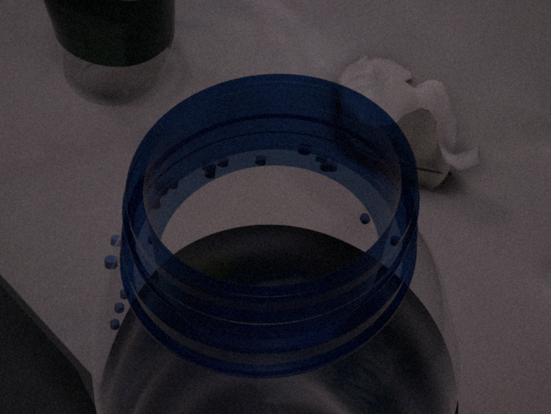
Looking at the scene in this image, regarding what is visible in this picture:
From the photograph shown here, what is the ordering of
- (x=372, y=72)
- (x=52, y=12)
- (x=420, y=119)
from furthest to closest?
(x=372, y=72)
(x=52, y=12)
(x=420, y=119)

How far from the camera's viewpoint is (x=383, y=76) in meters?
0.383

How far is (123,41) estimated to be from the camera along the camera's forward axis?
0.335 m

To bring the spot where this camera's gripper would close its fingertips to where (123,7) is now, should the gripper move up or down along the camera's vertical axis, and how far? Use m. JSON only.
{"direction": "up", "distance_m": 0.096}

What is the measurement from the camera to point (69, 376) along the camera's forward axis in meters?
1.080

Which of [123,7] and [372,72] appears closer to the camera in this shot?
[123,7]

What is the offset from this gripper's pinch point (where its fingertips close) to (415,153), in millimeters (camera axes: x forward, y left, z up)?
(257, -63, 33)

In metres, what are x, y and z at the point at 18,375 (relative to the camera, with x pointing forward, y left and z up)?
(1.079, 0.380, -0.249)

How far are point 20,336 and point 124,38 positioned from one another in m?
0.889

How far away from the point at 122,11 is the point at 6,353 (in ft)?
2.962

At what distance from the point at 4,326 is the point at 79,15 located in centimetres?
90.4

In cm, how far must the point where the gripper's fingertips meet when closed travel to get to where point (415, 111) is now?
25.1

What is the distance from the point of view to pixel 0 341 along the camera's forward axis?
111.0cm

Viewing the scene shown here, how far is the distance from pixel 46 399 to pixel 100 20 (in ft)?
2.807

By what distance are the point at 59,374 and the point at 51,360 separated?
0.026 metres

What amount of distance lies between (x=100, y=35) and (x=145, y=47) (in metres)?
0.021

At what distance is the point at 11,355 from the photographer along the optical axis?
3.601 ft

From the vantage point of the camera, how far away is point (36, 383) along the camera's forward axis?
107.3 centimetres

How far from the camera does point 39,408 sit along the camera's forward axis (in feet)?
3.448

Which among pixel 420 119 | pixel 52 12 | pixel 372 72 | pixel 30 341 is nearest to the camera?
pixel 420 119

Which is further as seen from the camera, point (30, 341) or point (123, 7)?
point (30, 341)

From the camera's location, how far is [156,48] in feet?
1.144

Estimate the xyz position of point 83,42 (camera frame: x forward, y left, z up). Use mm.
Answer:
(341, 90, 77)

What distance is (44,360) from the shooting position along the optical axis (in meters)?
1.094

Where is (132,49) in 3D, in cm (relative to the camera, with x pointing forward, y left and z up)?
(34.0, 6.7, 7.3)

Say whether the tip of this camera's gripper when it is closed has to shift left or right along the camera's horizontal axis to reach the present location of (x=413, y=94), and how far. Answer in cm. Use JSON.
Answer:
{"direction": "right", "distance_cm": 6.3}

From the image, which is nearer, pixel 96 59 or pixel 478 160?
pixel 478 160
